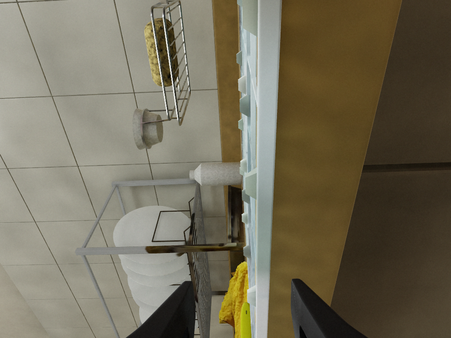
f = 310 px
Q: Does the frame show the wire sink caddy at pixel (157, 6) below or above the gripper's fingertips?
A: In the frame, the wire sink caddy at pixel (157, 6) is above the gripper's fingertips.
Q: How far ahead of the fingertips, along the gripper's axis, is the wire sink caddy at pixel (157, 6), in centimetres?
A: Roughly 38.2 centimetres.
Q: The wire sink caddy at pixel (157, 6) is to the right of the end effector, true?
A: no
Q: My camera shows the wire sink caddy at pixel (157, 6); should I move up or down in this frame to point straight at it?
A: Head up to aim at the wire sink caddy at pixel (157, 6).
